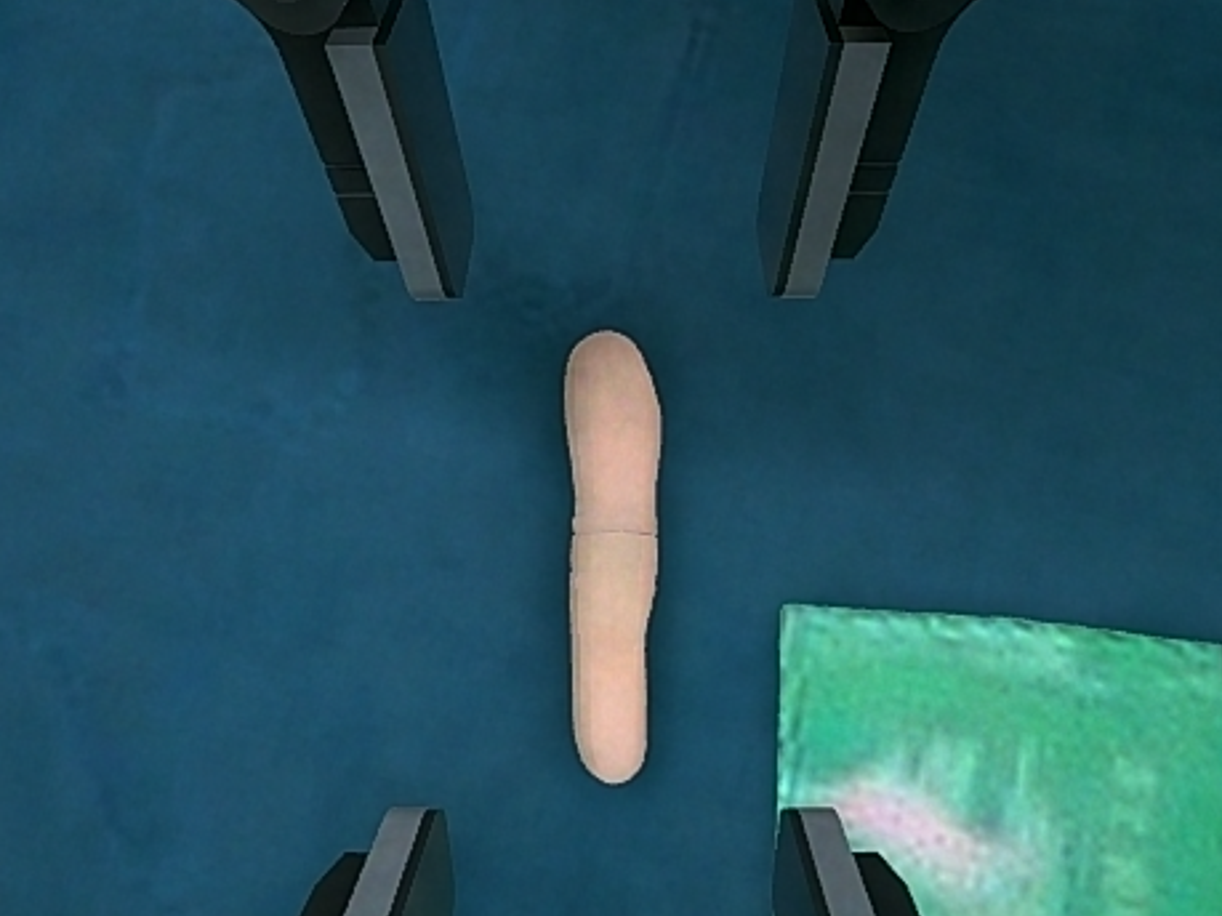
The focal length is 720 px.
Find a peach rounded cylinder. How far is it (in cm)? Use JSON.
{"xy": [626, 581], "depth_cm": 13.6}
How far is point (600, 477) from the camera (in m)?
0.14
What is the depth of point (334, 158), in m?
0.09
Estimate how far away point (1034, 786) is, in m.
0.14
